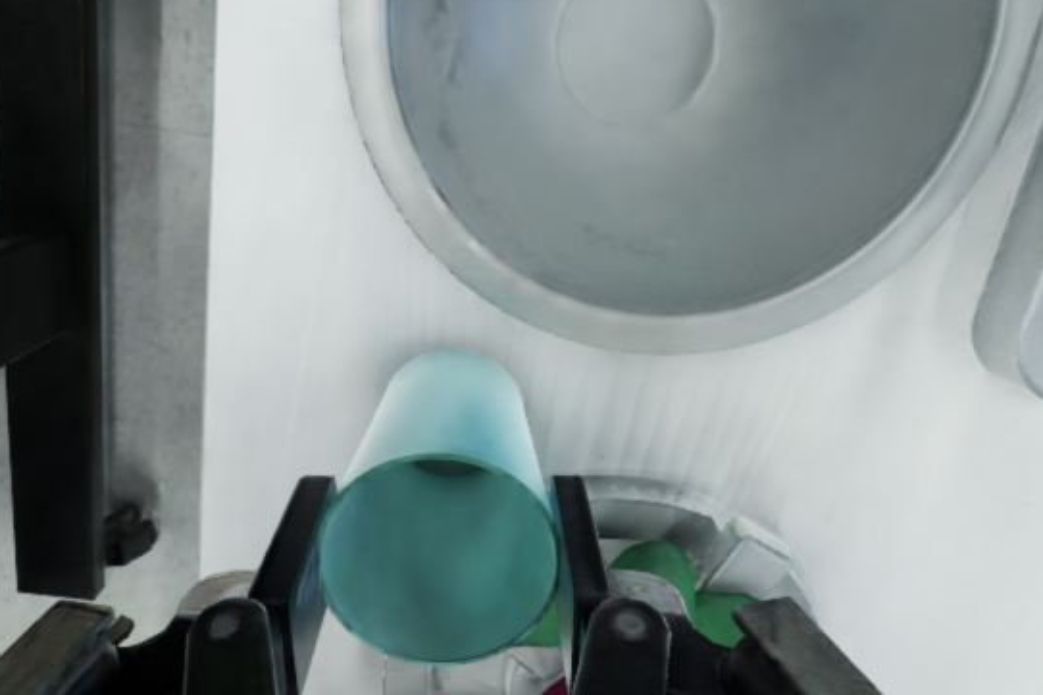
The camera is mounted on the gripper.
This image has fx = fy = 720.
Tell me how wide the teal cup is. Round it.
5 cm
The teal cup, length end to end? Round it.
6 cm
